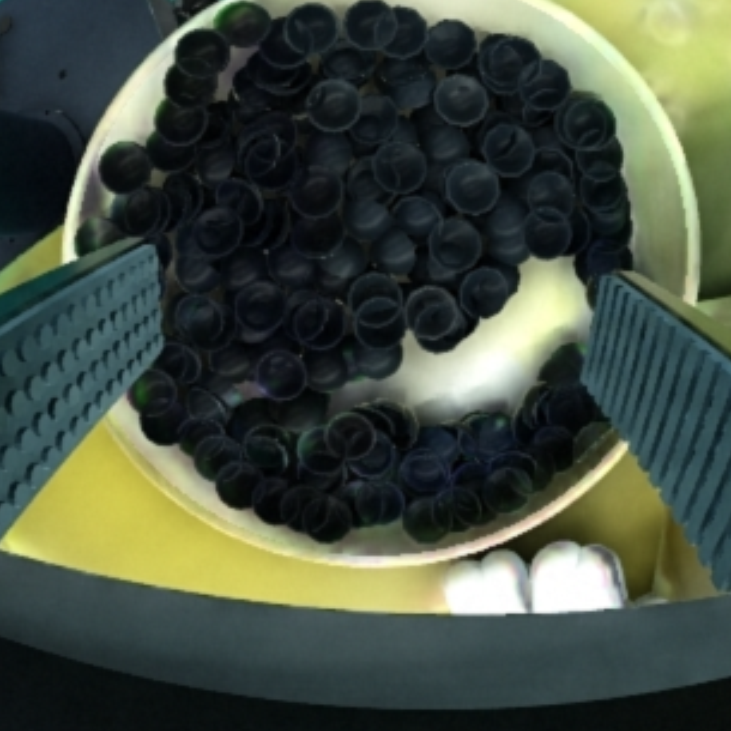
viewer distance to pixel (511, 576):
17.6 centimeters
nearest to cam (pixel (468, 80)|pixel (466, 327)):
pixel (468, 80)
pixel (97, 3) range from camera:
54.7 centimeters
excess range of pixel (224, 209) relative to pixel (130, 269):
6.7 centimeters
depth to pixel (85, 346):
7.1 centimeters
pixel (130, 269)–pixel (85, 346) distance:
2.0 centimeters
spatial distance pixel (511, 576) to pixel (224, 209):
15.2 centimeters
